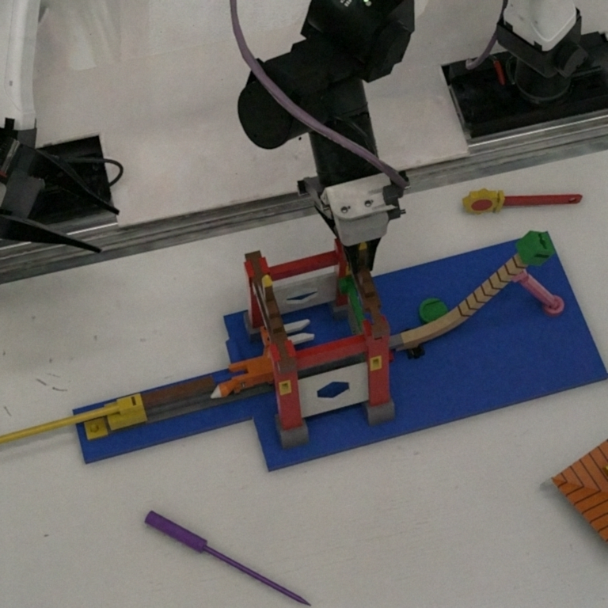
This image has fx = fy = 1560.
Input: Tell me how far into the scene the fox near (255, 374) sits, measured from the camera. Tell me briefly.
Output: Looks like 1.59 metres.
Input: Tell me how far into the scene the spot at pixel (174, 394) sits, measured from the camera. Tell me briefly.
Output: Looks like 1.59 metres.
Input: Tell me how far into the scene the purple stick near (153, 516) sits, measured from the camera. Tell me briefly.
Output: Looks like 1.57 metres.
